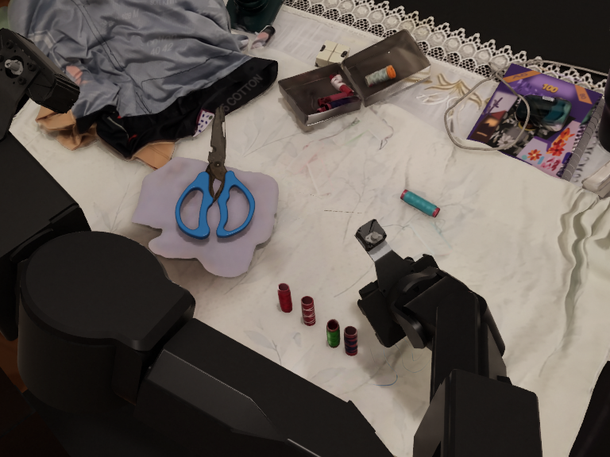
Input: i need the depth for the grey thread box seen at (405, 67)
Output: 1.49 meters
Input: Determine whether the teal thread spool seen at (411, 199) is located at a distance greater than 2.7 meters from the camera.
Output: no
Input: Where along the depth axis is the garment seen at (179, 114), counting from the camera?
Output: 1.45 meters
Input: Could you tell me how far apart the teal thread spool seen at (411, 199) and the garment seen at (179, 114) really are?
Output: 0.36 meters
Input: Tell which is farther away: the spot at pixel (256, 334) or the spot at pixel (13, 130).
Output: the spot at pixel (13, 130)
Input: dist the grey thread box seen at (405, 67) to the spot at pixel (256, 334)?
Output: 0.48 meters
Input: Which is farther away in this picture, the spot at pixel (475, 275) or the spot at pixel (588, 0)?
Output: the spot at pixel (588, 0)
